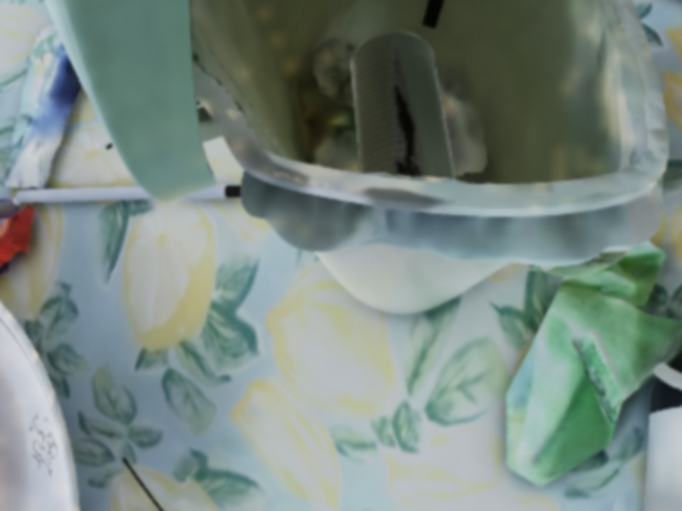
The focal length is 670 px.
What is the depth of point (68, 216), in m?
0.460
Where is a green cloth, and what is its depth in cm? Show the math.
Position in the image: (576, 391)
Edge pixels: (540, 325), (632, 394)
Size in the image = √((632 − 540)² + (394 − 325)²) = 115 px
Actual size ≈ 7.8 cm
Distance = focal length × actual size / size in the image = 670 × 7.8 / 115 = 45.4 cm
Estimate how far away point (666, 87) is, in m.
0.521
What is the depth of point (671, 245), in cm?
47.7
